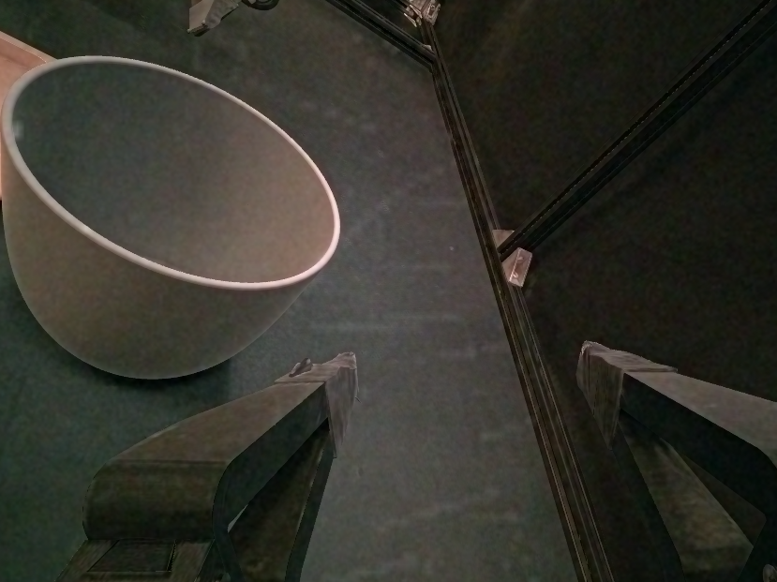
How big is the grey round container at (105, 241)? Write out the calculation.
Actual size ≈ 13.9 cm
Opposite edges: (170, 68), (170, 377)
Size in the image = 377 − 68 = 309 px
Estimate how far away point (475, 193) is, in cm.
58.1
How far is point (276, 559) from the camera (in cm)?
10.3
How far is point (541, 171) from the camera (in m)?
0.562
